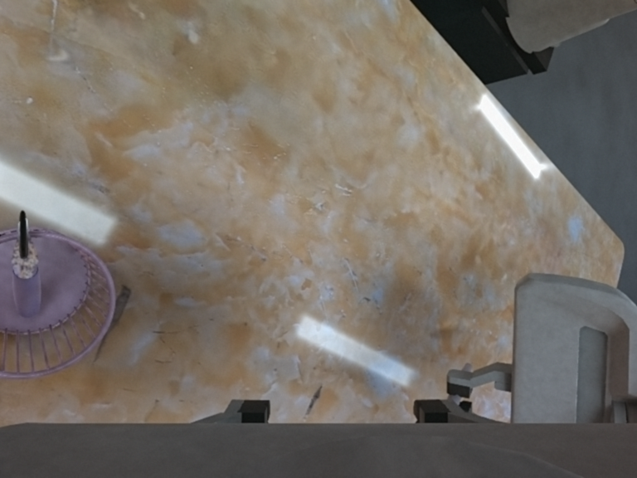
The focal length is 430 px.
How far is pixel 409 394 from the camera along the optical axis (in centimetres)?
55.2

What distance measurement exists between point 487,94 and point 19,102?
561 millimetres

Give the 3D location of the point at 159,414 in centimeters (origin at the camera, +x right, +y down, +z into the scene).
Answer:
(-13.7, 15.1, 36.7)

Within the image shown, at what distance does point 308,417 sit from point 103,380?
0.22 metres

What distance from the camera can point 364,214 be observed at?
49.0 cm

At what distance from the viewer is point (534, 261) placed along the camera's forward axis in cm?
71.5

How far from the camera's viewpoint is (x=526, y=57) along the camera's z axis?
65.6 cm

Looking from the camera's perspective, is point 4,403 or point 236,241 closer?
point 4,403

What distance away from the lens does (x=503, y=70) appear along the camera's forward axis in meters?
0.69

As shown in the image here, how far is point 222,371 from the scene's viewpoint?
1.309 ft

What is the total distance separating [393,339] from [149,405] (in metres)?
0.29

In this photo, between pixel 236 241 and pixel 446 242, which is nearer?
pixel 236 241

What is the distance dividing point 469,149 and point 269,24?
0.33m

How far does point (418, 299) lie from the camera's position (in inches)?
21.73

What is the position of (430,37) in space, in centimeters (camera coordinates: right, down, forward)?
(14.0, -25.3, 53.6)

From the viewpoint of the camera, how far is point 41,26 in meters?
0.30

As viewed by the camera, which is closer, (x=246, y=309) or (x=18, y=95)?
(x=18, y=95)

